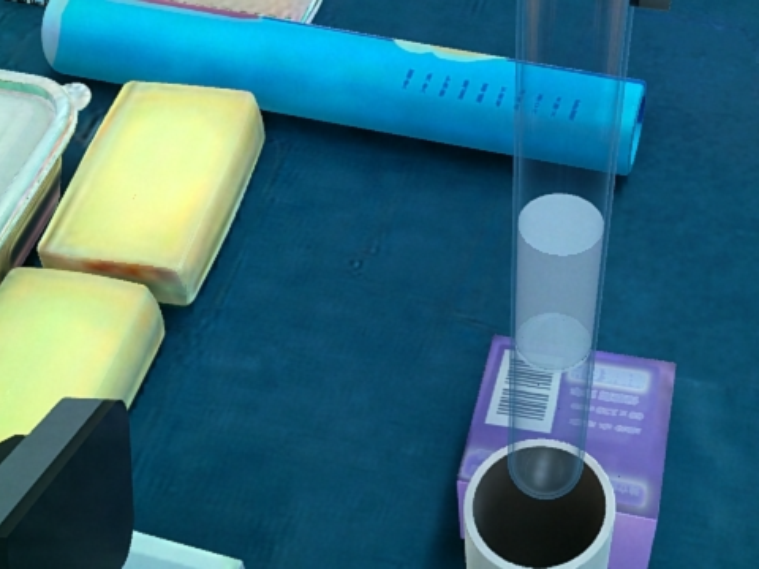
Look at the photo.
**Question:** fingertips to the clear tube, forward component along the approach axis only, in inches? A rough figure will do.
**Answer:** 4 inches

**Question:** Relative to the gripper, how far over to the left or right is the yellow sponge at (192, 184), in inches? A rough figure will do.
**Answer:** 5 inches left

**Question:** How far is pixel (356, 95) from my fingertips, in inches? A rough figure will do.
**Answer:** 17 inches

